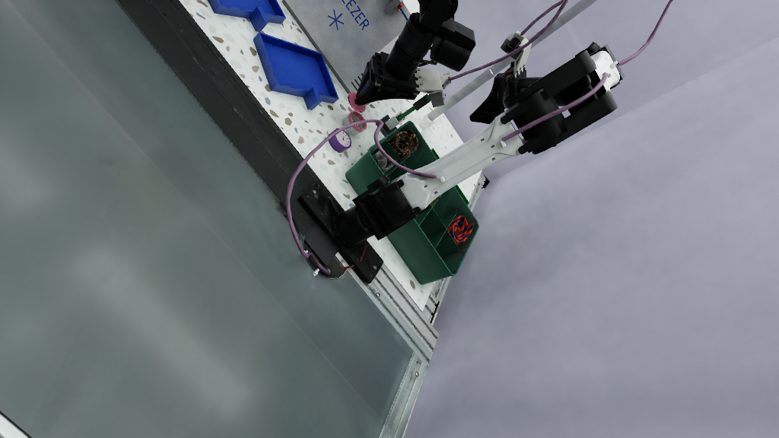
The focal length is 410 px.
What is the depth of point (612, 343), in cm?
56.9
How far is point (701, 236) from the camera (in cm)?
62.9
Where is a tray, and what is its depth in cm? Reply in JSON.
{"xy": [299, 80], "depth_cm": 84.0}
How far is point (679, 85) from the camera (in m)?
1.111
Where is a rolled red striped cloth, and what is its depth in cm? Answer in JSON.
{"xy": [459, 226], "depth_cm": 99.5}
